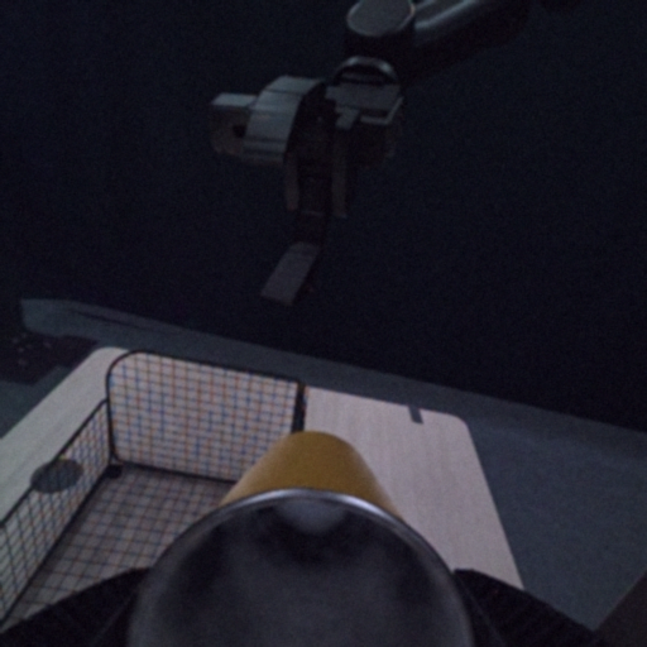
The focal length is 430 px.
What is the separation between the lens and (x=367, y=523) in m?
0.206

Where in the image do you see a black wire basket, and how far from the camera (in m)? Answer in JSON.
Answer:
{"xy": [110, 470], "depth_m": 0.475}

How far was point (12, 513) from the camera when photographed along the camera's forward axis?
0.314 metres

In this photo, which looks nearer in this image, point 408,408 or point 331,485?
point 331,485

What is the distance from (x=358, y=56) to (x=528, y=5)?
0.230m

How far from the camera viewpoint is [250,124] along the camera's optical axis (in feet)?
0.821

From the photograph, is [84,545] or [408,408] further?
[408,408]

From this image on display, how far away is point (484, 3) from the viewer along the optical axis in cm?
47.8

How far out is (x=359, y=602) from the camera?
0.168 m

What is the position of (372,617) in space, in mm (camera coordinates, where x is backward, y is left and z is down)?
(-157, -18, 108)

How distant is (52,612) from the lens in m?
0.105

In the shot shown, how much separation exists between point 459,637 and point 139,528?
0.404 meters

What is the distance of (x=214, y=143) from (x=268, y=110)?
0.195 meters

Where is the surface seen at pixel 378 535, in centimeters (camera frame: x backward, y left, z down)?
(-18.8, -2.4, 9.3)

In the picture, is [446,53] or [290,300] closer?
[290,300]

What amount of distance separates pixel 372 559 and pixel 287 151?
22.1 centimetres

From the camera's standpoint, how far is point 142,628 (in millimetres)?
103

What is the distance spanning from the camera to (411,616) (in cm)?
13.8
